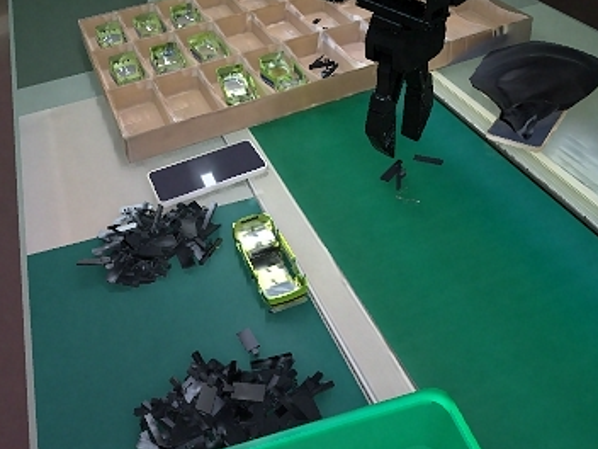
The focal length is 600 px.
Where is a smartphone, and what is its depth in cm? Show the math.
Location: (175, 187)
Edge pixels: (152, 191), (259, 153)
Apparent size = √((259 - 152)² + (191 - 153)²) = 114 px
True size ≈ 15.9 cm
Depth = focal length · true size / apparent size = 600 · 15.9 / 114 = 83.7 cm
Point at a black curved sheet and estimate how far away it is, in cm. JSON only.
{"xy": [534, 79], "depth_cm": 86.6}
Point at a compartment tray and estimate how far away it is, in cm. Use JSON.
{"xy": [174, 101], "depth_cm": 101.5}
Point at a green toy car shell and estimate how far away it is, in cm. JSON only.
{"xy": [289, 291], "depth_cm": 66.7}
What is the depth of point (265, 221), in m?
0.744
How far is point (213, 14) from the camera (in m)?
1.273
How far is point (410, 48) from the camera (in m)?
0.673
